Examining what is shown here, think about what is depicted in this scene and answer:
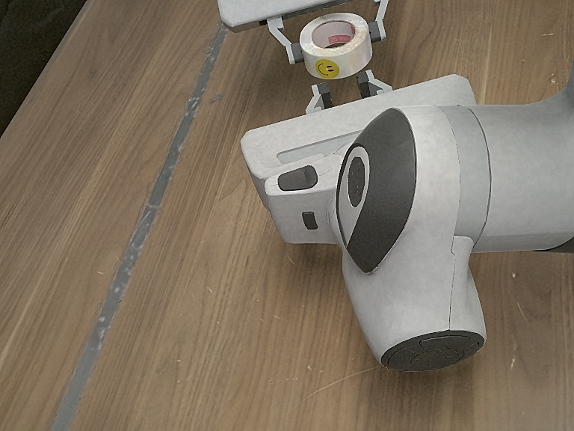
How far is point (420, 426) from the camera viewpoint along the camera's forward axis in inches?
25.62

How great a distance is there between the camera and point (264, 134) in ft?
2.161

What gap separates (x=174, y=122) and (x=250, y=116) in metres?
0.101

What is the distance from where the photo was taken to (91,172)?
0.952m

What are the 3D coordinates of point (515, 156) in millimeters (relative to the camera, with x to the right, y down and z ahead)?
(136, -35, 459)

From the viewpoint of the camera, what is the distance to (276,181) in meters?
0.602

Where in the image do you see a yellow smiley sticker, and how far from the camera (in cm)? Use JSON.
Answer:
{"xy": [327, 69], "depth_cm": 72.6}

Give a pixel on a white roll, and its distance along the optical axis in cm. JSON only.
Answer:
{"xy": [349, 53], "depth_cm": 71.5}

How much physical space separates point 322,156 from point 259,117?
0.350 m

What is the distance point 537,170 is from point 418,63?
0.516 metres

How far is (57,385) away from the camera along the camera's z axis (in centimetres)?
75.7

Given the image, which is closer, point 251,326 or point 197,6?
point 251,326

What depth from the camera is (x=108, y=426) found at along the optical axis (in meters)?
0.715

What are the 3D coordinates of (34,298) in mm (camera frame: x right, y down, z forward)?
(-274, 90, 838)

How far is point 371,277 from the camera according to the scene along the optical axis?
0.511 meters

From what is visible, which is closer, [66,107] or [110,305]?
[110,305]

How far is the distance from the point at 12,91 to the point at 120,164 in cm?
24.9

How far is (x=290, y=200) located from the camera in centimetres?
59.6

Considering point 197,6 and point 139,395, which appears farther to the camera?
point 197,6
